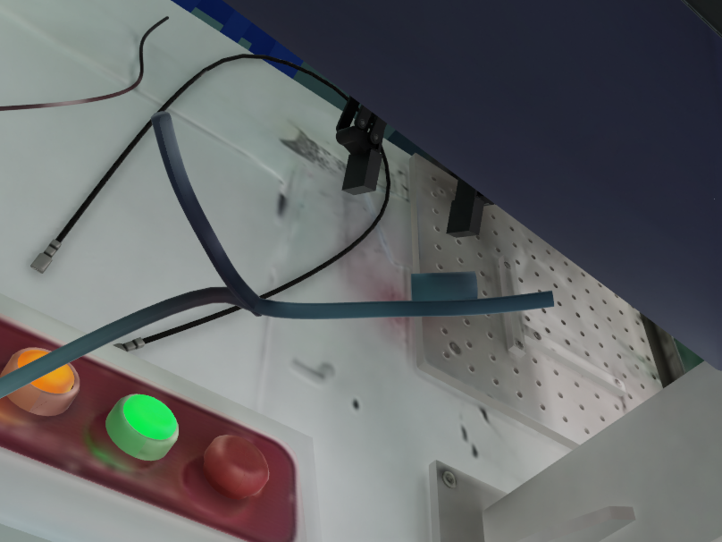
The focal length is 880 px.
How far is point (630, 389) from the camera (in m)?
0.827
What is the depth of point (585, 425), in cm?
73.6
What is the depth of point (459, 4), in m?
0.306
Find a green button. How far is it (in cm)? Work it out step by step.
Pixel: (164, 423)
Edge pixels: (127, 399), (172, 433)
Size in the image = √((172 - 127)² + (433 - 399)²) = 56 px
True size ≈ 2.6 cm
Depth = focal length × true size / size in the image = 880 × 2.6 / 56 = 40.9 cm
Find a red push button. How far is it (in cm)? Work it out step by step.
Pixel: (234, 462)
Edge pixels: (207, 447), (262, 488)
Size in the image = √((262 - 207)² + (488 - 447)²) = 69 px
True size ≈ 3.2 cm
Depth = focal length × true size / size in the image = 880 × 3.2 / 69 = 40.8 cm
